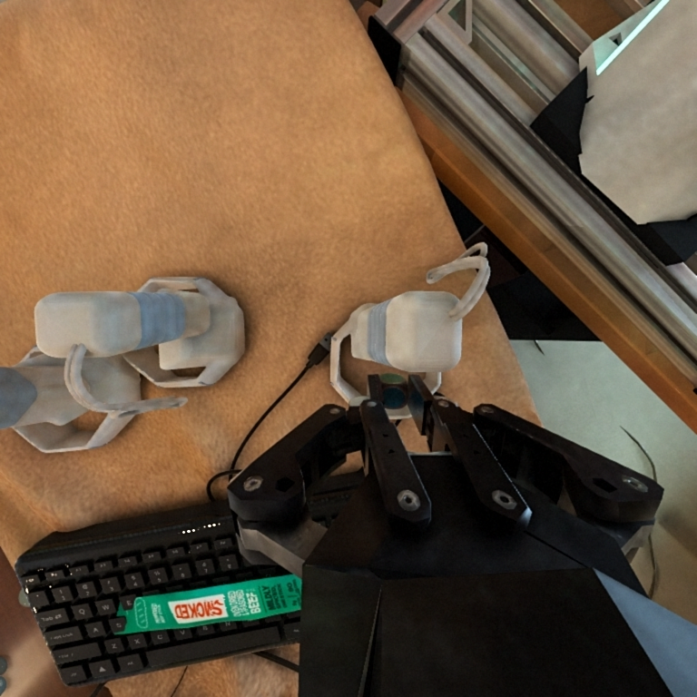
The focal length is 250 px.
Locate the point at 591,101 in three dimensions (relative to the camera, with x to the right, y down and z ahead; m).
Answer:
(0.191, -0.195, 0.196)

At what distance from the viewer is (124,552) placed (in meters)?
0.199

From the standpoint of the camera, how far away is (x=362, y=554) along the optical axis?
60 millimetres

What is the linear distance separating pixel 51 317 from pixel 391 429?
146mm

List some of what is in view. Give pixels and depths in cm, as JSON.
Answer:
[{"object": "white controller", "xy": [218, 335], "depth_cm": 19.0}, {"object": "green packaging", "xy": [181, 610], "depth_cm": 19.8}, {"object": "black usb cable", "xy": [315, 355], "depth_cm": 21.6}]

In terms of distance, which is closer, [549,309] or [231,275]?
[231,275]

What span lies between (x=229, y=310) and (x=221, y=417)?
0.099m

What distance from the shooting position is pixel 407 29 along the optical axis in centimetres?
21.5

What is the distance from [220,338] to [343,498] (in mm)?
161

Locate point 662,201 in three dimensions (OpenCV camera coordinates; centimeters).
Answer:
(23.4, -11.0, 18.6)

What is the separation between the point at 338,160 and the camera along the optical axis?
216 mm

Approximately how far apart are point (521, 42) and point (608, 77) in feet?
0.282

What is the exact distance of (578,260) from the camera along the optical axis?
247 mm

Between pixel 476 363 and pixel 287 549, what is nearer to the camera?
pixel 287 549

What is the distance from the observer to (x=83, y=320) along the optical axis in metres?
0.103

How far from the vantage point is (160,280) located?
0.644 ft

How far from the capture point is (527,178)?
0.223 metres

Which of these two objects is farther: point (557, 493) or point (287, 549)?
point (557, 493)
